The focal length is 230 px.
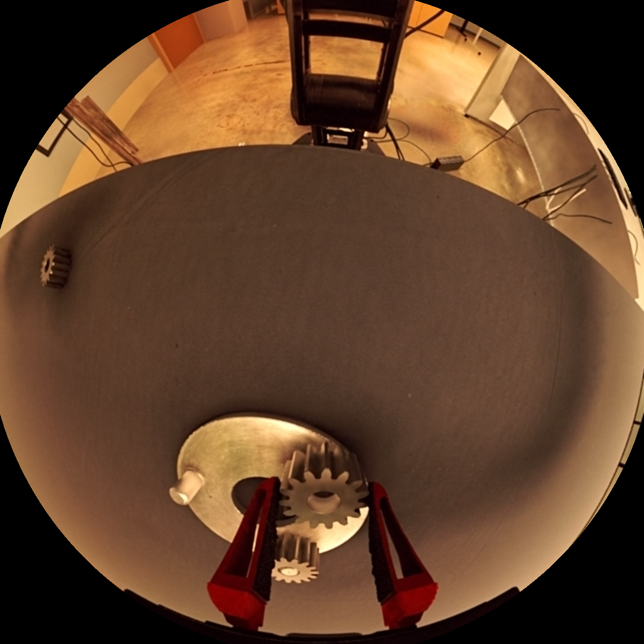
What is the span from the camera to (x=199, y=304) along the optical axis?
0.424ft

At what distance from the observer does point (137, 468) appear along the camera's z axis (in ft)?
0.41

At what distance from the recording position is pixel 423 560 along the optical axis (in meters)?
0.12

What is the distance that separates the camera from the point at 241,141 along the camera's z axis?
1.05 meters

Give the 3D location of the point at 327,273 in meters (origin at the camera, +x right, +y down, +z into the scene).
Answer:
(0.003, -0.028, 0.130)

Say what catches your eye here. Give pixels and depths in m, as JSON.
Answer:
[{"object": "planetary gear", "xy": [64, 276], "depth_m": 0.125}, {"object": "silver gear", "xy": [300, 474], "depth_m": 0.089}]

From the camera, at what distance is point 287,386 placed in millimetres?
128

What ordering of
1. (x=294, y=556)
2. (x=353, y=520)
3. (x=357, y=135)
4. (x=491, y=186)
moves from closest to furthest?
(x=294, y=556) → (x=353, y=520) → (x=357, y=135) → (x=491, y=186)

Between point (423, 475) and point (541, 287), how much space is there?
0.582ft

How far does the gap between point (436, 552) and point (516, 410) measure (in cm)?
16.1

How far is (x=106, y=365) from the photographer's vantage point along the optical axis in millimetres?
128

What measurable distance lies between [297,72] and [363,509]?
1.773 ft

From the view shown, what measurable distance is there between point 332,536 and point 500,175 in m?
1.98

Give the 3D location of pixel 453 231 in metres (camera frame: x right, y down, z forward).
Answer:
(0.089, -0.062, 0.131)

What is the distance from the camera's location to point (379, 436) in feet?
0.42

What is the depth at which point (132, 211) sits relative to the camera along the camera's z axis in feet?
0.43

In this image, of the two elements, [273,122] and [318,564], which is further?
[273,122]

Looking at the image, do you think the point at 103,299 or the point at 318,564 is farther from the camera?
the point at 103,299
